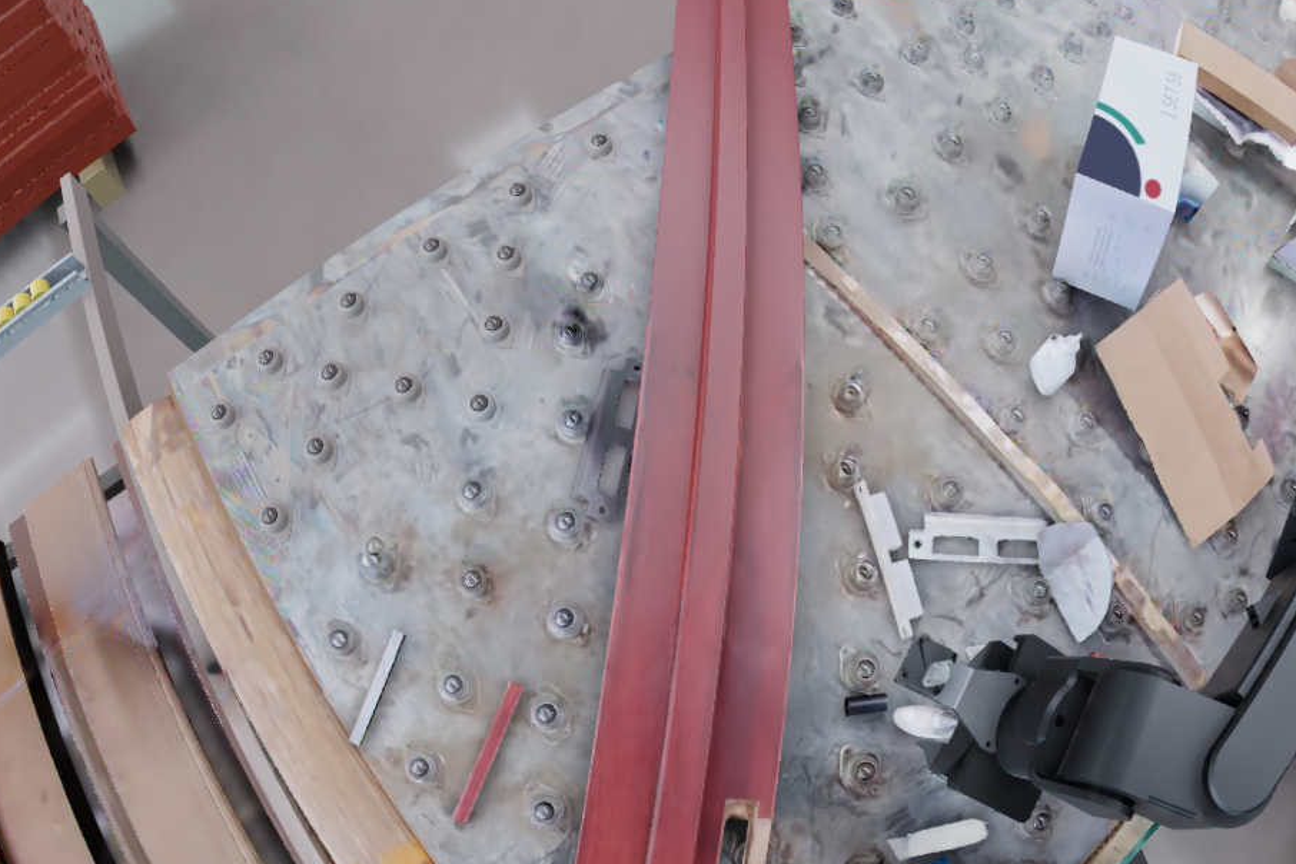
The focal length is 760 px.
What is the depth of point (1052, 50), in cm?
78.2
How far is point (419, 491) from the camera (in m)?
0.618
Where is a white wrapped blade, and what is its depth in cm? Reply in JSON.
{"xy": [903, 846], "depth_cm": 44.4}
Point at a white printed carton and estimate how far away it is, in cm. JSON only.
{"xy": [1132, 222], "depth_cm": 51.6}
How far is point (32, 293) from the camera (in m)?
0.762
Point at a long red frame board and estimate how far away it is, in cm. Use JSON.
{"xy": [734, 182], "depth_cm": 66.6}
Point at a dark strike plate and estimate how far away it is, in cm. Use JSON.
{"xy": [594, 448], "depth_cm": 61.5}
